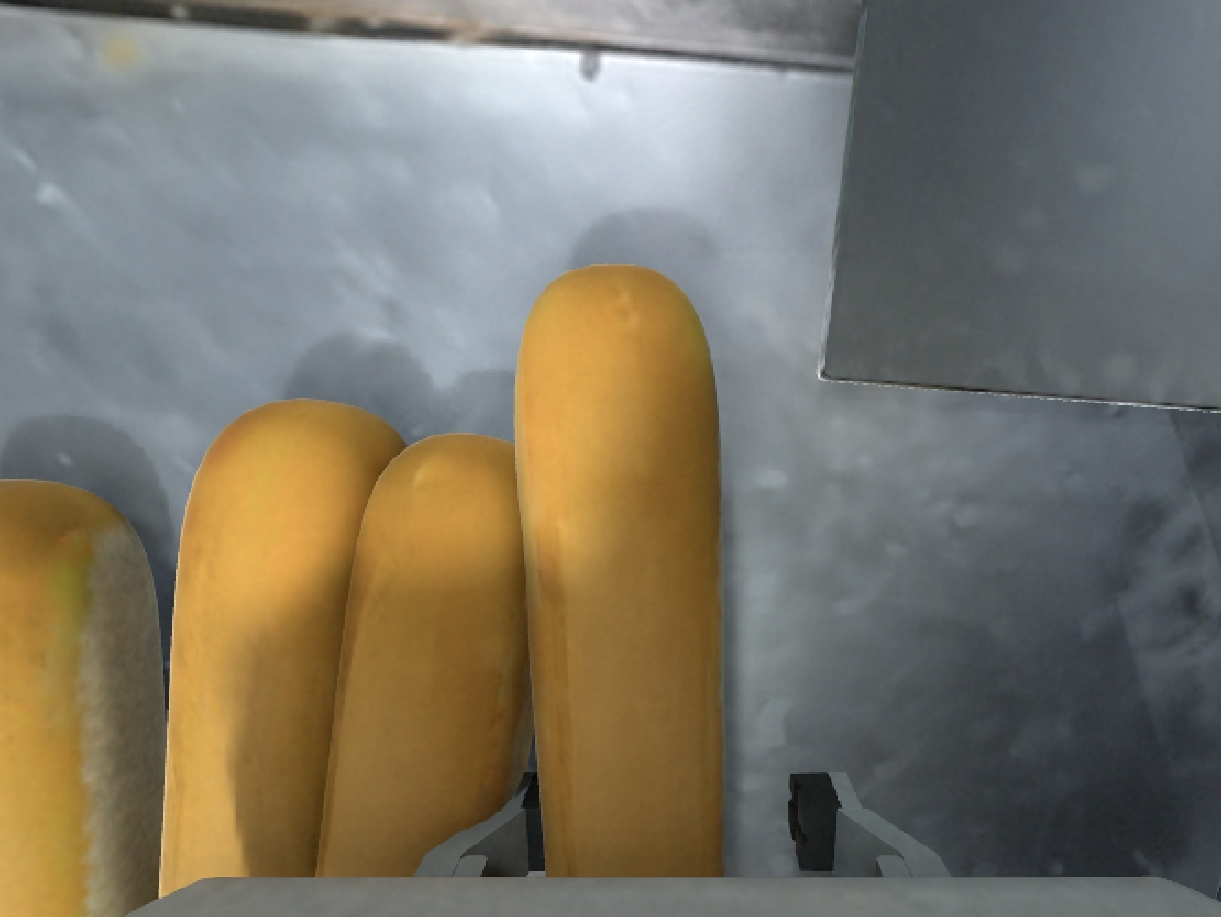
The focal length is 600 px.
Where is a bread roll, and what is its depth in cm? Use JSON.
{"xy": [660, 804], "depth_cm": 13.2}
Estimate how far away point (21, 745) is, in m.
0.135
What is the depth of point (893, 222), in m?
0.144
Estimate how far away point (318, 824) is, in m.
0.139
